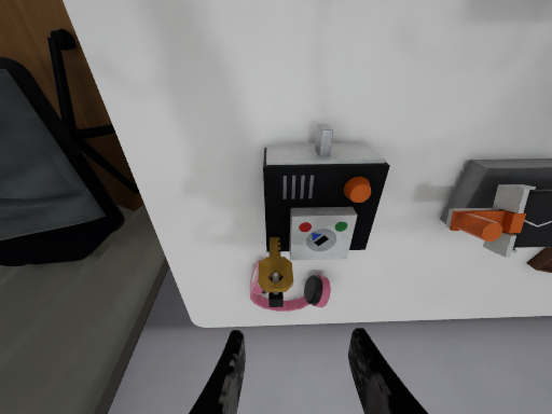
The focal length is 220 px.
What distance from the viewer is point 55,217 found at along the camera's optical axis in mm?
557

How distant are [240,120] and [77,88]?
1.024 meters

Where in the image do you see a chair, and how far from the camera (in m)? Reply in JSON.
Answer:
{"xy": [46, 203], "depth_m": 0.549}

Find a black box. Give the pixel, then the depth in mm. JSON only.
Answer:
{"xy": [305, 214], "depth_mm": 201}

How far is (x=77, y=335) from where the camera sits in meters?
0.574

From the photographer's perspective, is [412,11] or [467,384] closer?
[412,11]

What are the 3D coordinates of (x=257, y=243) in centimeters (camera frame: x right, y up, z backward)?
(-2.7, -5.1, -30.9)

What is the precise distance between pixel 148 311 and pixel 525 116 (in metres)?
0.688

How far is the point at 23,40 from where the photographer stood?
2.478ft

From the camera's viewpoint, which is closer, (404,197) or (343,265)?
(404,197)

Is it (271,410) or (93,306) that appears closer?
(271,410)

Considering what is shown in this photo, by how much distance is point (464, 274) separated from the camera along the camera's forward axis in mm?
356

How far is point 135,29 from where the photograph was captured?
0.587 ft

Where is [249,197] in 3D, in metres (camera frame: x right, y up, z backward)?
(-0.033, 0.011, -0.268)

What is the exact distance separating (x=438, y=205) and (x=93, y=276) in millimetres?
922

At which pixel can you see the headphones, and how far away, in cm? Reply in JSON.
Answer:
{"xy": [315, 283], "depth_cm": 31.8}

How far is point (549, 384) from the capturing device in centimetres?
37.4

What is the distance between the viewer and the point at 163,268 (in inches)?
23.31

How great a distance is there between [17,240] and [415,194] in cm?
105.4

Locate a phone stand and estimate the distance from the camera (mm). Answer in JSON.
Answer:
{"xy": [482, 185], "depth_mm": 235}

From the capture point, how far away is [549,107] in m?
0.219

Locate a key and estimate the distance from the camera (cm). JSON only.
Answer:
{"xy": [287, 278], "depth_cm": 17.2}
